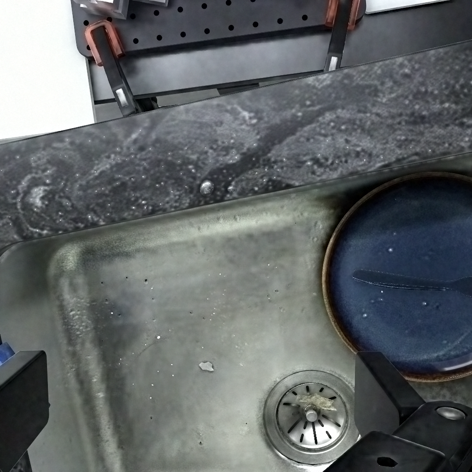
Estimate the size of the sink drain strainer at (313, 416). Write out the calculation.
True size: about 8.1 cm
Edges: (288, 391), (336, 439)
Size in the image = sqrt((336 - 288)^2 + (439 - 391)^2) = 68 px
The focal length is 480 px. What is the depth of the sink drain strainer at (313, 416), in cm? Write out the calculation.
Depth = focal length * true size / size in the image = 480 * 8.1 / 68 = 57.2 cm
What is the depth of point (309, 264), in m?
0.545
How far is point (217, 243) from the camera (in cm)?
54.9
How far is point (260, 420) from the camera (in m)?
0.567
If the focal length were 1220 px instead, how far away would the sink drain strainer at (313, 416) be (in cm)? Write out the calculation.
Depth = focal length * true size / size in the image = 1220 * 8.1 / 68 = 145.3 cm
